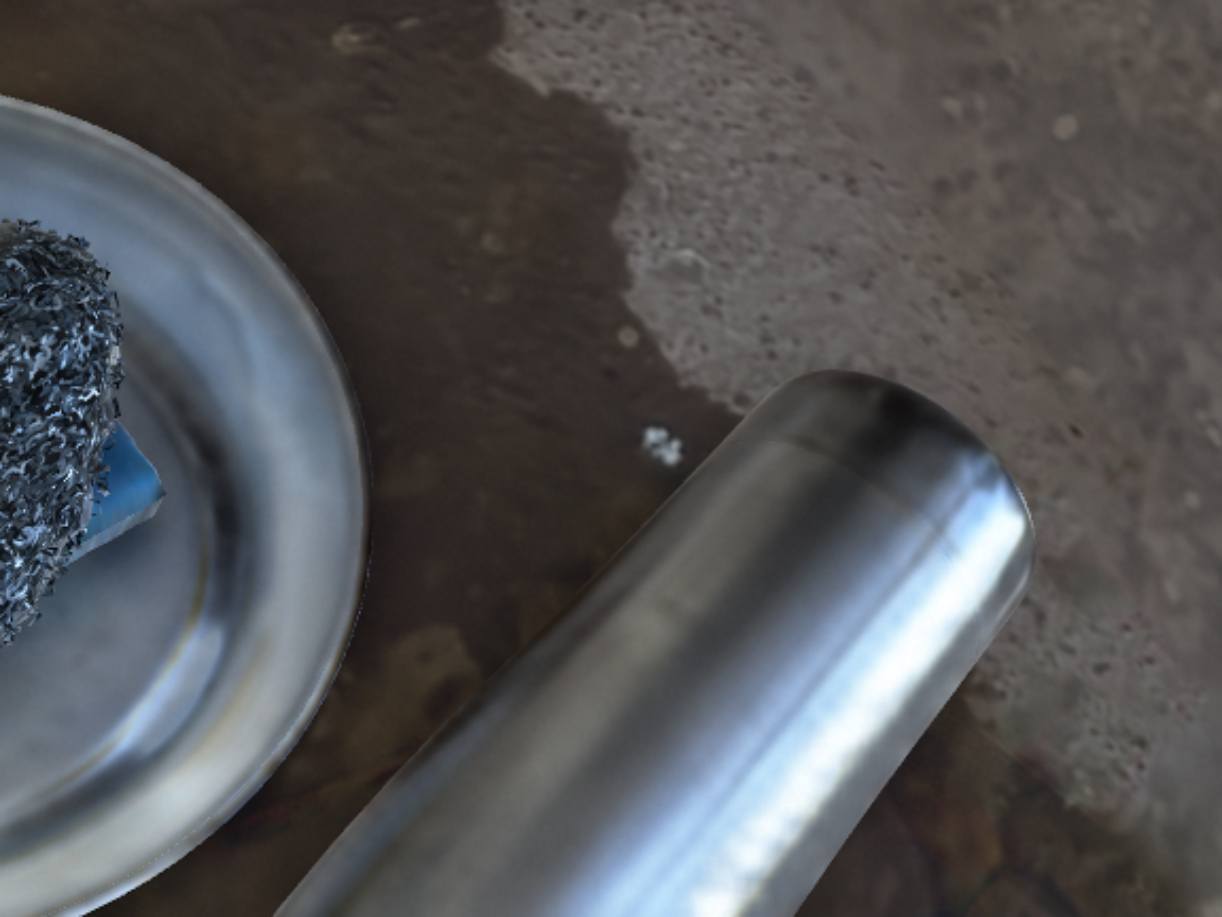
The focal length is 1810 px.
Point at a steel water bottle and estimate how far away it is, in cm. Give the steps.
Location: (654, 756)
Opposite edges: (560, 611), (824, 872)
Size in the image = sqrt((824 - 560)^2 + (872 - 611)^2) = 371 px
Real size ≈ 6.4 cm
Depth = focal length * real size / size in the image = 1810 * 6.4 / 371 = 31.2 cm
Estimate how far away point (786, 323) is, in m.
0.420
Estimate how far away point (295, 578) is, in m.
0.354
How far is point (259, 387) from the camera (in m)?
0.374
